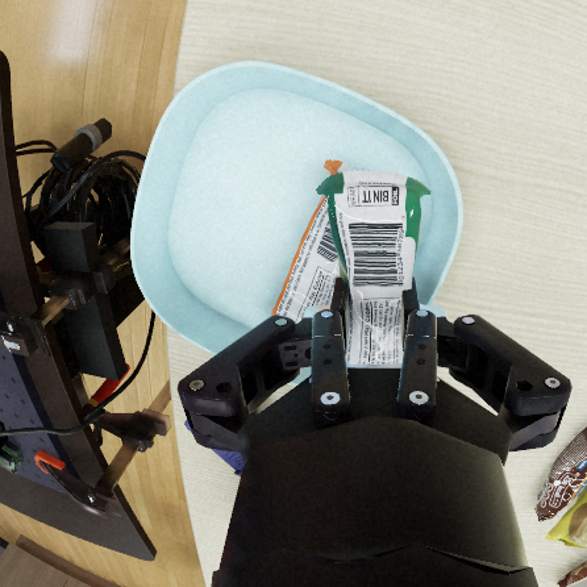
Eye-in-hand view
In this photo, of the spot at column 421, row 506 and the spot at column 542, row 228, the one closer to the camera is the spot at column 421, row 506.
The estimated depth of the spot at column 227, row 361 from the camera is 15.6 cm.
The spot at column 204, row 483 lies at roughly 41.0 cm from the camera.
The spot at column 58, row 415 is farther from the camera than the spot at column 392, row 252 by 19.0 cm.
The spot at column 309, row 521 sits 7.3 cm from the camera.
